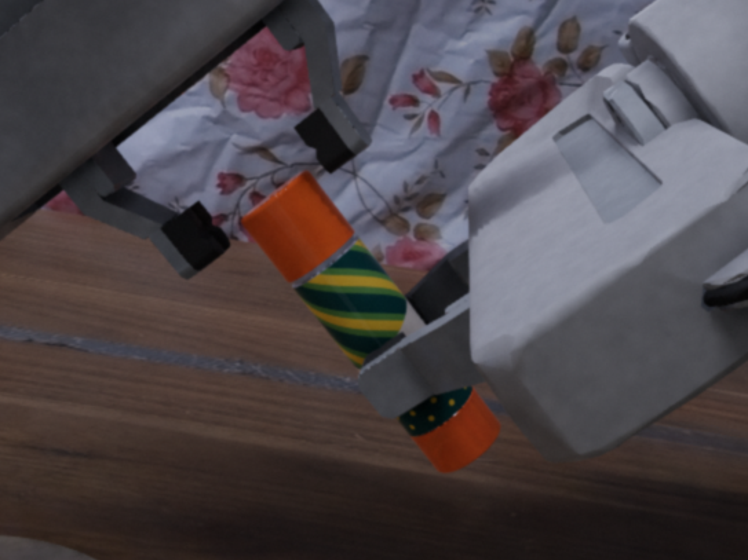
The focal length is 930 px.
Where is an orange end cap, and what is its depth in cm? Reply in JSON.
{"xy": [313, 222], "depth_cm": 27.8}
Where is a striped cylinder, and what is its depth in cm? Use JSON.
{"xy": [334, 297], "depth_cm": 28.3}
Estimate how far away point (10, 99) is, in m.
0.266
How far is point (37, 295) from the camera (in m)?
0.588
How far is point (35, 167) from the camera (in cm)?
27.1
